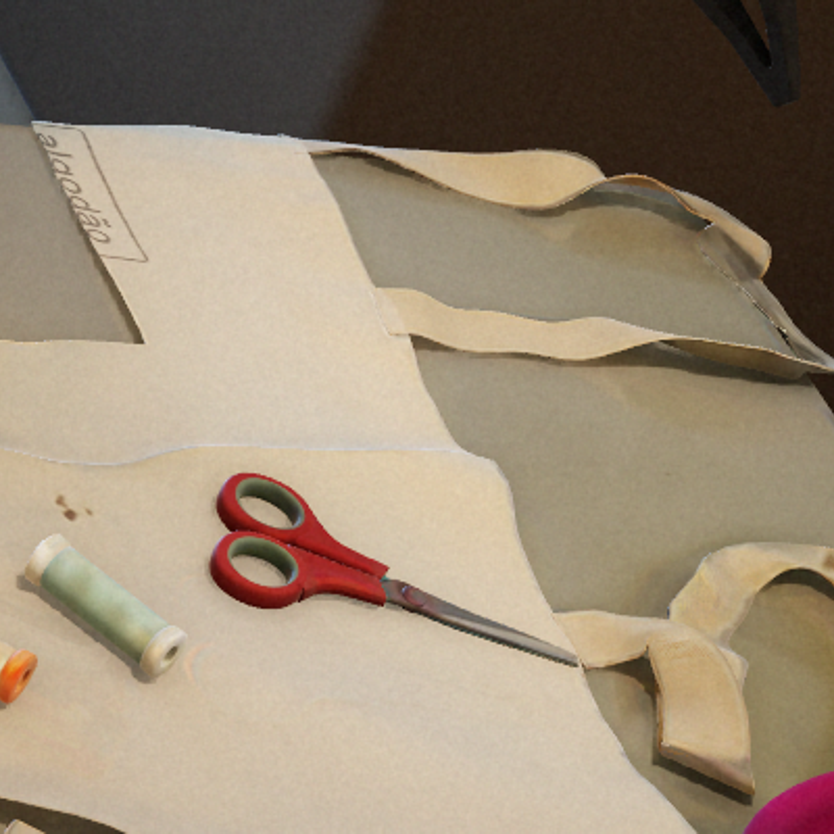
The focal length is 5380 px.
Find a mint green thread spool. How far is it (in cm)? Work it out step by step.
Location: (146, 626)
Opposite edges: (35, 550), (175, 660)
Size in the image = sqrt((175 - 35)**2 + (660 - 550)**2) = 178 px
True size ~ 5.8 cm
Depth = focal length * true size / size in the image = 5380 * 5.8 / 178 = 175.3 cm
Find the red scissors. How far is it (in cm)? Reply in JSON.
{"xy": [338, 574], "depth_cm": 181.0}
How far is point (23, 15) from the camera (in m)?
3.58
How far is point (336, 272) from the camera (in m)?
1.98
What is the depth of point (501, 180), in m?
2.08
